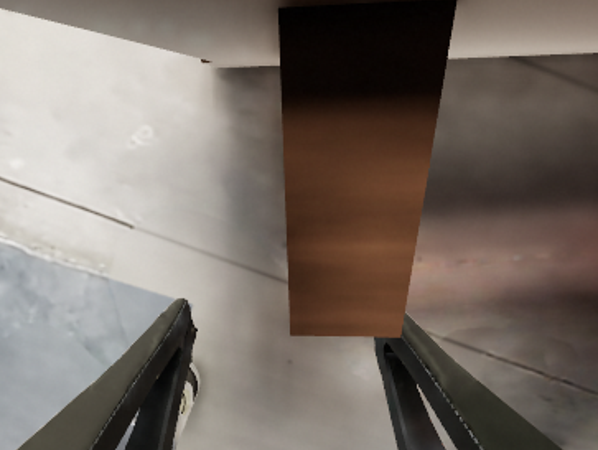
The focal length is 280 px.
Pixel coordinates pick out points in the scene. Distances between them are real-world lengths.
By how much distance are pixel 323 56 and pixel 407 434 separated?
9.5 cm

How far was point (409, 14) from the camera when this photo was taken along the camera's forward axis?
0.038 m

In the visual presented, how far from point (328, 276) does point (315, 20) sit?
45mm

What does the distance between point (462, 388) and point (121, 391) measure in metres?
0.071

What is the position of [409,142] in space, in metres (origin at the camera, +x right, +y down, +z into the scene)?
(0.018, -0.014, 0.047)

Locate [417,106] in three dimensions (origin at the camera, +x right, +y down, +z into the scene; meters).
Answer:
(0.019, -0.019, 0.044)

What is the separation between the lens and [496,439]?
55mm

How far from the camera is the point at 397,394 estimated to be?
0.088 meters

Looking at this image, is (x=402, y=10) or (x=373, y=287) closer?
(x=402, y=10)

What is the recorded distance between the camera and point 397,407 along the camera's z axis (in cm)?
8.7

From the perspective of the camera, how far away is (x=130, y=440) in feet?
0.259

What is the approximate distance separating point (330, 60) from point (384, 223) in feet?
0.098

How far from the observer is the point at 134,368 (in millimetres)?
66

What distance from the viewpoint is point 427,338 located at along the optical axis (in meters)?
0.079

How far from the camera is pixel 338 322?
66mm

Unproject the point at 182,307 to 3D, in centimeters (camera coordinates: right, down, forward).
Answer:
(-3.7, 2.5, 9.0)

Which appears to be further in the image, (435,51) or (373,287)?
(373,287)

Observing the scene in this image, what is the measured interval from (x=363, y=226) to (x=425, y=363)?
3.9cm

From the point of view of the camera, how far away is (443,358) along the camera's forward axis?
0.237 feet
